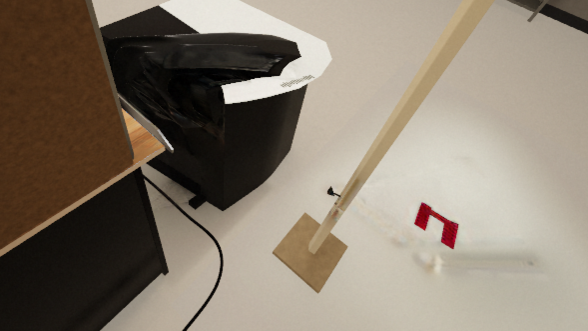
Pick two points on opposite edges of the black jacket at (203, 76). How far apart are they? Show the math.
Actual size ~ 23.1 cm
Endpoints: (202, 33), (206, 123)
Size in pixels = sqrt((206 - 202)**2 + (123 - 33)**2) = 90 px
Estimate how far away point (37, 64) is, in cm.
27.7
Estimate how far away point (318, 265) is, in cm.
93.9
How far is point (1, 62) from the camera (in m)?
0.25
